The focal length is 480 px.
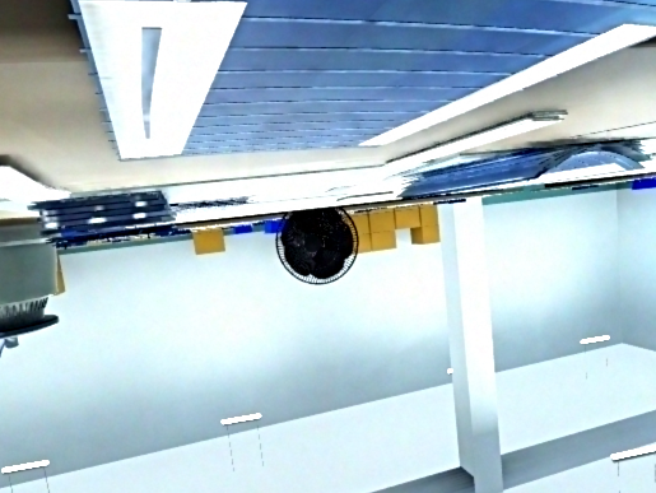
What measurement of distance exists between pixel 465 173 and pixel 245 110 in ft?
1.28

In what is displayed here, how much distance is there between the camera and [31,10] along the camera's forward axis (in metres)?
0.12

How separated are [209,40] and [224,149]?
0.16 m

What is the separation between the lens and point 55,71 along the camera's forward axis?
0.13 m

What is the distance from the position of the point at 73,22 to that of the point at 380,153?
280 millimetres

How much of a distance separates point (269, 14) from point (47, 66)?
0.06 m

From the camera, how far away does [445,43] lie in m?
0.14

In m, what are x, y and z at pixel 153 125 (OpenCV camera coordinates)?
(-0.065, -0.045, 0.185)

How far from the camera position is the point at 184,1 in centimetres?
9.1

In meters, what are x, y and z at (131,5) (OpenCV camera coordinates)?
(-0.035, -0.043, 0.090)

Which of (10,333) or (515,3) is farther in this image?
(10,333)

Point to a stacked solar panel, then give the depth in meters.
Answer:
(578, 164), 0.519 meters

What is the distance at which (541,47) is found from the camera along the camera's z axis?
148 mm

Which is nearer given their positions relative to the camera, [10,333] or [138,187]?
[138,187]

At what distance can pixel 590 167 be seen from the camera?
51.8 centimetres

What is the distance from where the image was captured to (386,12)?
0.363 ft

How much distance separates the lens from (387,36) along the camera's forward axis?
0.412ft

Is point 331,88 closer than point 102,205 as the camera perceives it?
Yes

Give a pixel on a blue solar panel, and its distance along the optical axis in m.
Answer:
[420,22], 0.118 m
